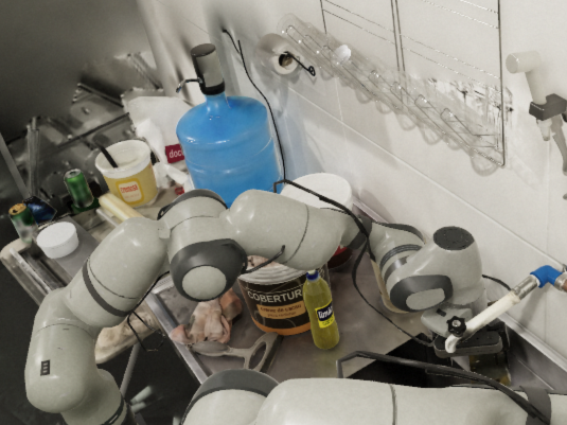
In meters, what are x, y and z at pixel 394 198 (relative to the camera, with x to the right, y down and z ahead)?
(0.263, -0.033, 1.829)

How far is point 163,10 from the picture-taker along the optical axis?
2.804 m

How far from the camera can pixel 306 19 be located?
1.824 meters

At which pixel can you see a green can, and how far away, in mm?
[22,211], 2450 mm

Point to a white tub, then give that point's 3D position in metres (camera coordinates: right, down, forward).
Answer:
[61, 234], at (-0.640, 0.064, 2.274)

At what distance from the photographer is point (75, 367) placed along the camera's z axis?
4.255ft

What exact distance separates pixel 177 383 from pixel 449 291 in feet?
5.867

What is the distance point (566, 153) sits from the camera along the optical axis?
1.217 m

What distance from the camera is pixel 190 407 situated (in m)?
0.773

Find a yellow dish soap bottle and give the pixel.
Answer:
[319,306]

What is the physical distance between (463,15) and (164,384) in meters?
2.067

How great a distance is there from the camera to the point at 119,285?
1.253 m

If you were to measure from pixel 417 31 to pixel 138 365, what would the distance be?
6.677 feet

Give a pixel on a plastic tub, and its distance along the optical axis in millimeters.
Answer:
(135, 171), 2480 millimeters

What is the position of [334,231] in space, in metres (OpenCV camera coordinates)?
(0.085, 0.032, 1.292)

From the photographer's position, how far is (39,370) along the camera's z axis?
4.200 ft

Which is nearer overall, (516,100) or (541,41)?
(541,41)

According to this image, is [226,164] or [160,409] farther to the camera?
[160,409]

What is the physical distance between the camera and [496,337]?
1.392 m

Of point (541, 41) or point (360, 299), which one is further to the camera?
point (360, 299)

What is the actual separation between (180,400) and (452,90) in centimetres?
184.3
